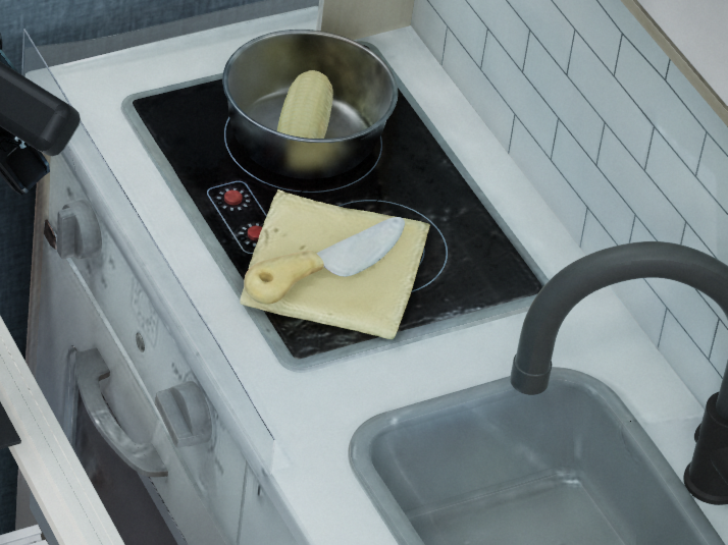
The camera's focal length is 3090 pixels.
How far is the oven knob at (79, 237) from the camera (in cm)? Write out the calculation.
Physical span ≈ 4.2 cm
Opposite edges: (79, 198), (79, 259)
Span in the image = 259 − 198 = 61 px
Distance from the camera = focal length × physical span ÷ span in the image = 3090 × 4.2 ÷ 61 = 212.8 cm
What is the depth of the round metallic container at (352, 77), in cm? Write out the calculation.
Physical span ≈ 11.3 cm
Opposite edges: (228, 104), (395, 104)
Span in the image = 395 − 228 = 167 px
Distance from the camera = focal length × physical span ÷ span in the image = 3090 × 11.3 ÷ 167 = 209.1 cm
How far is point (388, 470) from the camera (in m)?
1.924
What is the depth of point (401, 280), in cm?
199.9
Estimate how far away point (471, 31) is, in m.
2.121
